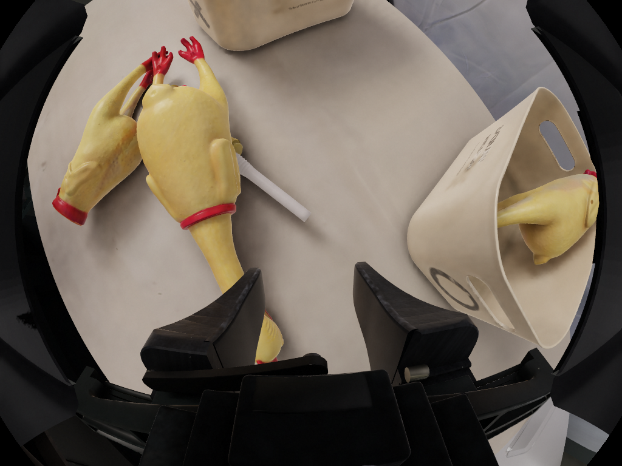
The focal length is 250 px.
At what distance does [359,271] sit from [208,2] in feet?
0.977

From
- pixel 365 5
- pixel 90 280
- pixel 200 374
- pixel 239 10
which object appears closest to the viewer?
pixel 200 374

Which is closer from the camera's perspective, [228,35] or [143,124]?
[143,124]

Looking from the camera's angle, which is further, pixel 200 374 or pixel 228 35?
pixel 228 35

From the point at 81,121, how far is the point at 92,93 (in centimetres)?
4.8

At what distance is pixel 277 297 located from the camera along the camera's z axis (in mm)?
248

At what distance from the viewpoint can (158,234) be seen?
0.778ft

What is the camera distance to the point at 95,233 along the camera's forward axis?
0.741 feet

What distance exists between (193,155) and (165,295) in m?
0.161

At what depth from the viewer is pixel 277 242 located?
0.252 meters

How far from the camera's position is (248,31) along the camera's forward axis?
21.9 centimetres

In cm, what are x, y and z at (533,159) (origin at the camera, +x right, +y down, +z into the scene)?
(30.8, -10.2, 23.5)

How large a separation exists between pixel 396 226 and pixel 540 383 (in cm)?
23.2

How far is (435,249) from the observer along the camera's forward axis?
198mm

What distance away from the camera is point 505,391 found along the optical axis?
0.135 feet

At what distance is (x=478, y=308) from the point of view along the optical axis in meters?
0.190

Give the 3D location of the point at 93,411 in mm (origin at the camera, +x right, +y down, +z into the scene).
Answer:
(-62, 51, 38)

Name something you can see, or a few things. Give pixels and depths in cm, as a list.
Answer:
- headless yellow rubber chicken (105, 166): 18.3 cm
